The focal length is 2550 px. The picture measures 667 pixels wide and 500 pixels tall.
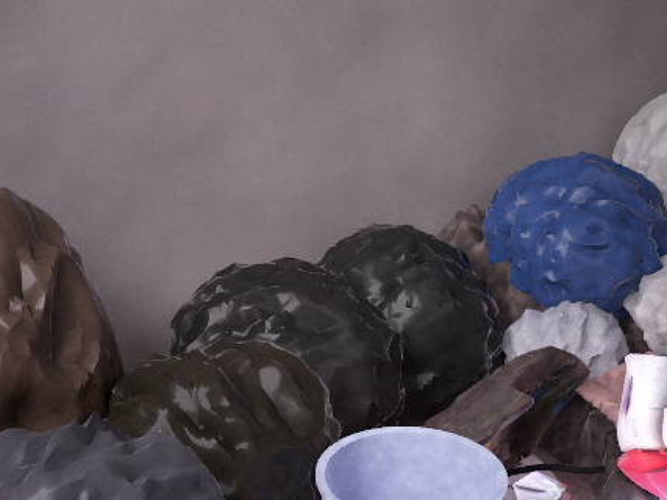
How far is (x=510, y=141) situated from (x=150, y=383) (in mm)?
1095

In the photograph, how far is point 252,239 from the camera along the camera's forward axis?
4222 mm

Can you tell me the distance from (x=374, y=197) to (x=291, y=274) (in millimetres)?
435

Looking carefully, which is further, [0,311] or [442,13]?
[442,13]

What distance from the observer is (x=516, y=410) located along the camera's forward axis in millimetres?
3790

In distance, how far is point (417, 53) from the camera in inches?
167.45

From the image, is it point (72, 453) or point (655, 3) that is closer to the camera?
point (72, 453)

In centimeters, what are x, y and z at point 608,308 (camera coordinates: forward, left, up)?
(419.1, -45.2, -9.6)

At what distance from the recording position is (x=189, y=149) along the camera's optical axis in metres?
4.079

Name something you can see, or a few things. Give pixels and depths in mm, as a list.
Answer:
- blue bag (556, 246): 4138 mm
- white cylinder (644, 419): 3931 mm

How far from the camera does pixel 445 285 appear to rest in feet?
13.382

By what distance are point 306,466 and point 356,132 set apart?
86.0 cm

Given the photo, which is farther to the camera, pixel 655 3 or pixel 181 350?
pixel 655 3

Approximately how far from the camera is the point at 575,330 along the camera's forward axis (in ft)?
13.518

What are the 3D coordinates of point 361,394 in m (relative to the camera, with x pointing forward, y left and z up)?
(3.876, -0.043, -0.220)

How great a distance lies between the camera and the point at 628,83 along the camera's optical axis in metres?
4.541

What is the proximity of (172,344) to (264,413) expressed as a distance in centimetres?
45.7

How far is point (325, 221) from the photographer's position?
429.1 cm
